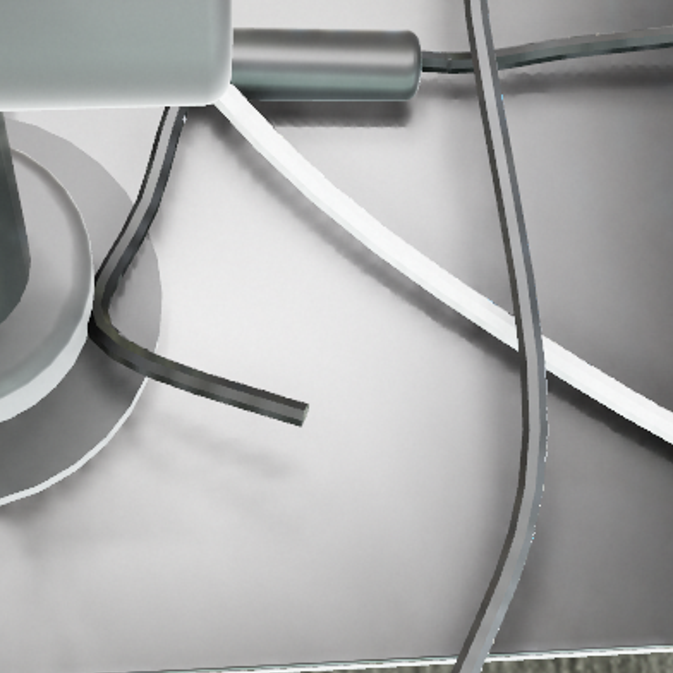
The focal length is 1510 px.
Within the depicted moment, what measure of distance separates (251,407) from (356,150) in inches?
2.56

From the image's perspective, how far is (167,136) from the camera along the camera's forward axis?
279 mm

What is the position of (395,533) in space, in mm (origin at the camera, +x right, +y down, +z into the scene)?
(11, 35, 276)

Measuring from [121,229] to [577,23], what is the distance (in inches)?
4.11

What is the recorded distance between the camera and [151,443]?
27.4cm

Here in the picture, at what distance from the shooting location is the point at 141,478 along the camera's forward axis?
273 millimetres

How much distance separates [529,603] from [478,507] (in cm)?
1.9

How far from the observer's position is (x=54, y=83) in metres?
0.145

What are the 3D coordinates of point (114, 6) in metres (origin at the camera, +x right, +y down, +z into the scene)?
(-0.021, -0.031, 0.139)

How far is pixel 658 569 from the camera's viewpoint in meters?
0.281

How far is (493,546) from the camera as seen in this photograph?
0.278 m

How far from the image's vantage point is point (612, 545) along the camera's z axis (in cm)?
28.1

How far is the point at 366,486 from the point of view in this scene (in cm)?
27.8

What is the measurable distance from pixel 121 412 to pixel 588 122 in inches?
4.34

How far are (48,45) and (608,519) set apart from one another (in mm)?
172

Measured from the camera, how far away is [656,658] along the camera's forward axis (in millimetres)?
1113

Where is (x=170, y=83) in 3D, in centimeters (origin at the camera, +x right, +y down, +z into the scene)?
(-1.6, -2.5, 14.6)

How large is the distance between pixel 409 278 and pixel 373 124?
32mm
